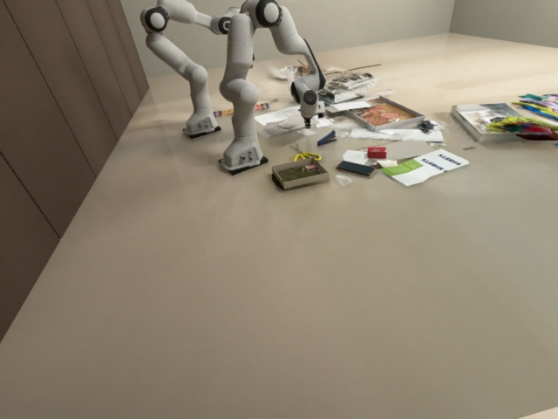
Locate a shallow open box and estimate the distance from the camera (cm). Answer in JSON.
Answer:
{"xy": [307, 178], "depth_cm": 131.1}

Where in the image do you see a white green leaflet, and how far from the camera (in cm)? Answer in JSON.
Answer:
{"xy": [414, 173], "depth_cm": 131.7}

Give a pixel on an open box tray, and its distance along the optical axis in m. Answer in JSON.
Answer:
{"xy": [381, 115], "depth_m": 1.896}

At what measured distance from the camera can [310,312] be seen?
0.824m

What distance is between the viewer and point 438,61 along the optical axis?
2858 millimetres

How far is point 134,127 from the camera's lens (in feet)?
7.320

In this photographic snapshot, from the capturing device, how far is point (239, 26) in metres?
1.232

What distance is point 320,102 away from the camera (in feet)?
5.327

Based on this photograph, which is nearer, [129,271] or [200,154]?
[129,271]

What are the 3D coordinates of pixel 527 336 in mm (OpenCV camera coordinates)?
(579, 295, 711)

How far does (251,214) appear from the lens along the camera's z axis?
1212 millimetres

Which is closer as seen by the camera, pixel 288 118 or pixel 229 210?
pixel 229 210

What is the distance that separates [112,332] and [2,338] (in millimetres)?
313

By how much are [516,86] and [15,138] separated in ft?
9.169

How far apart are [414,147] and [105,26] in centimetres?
230.3

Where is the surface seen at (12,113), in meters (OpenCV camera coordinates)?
(-0.935, -0.335, 1.074)

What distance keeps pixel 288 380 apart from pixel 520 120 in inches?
66.14

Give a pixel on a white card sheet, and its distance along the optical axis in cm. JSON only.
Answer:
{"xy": [263, 120], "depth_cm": 206.0}

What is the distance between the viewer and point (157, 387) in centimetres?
70.5

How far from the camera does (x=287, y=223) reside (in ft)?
3.754
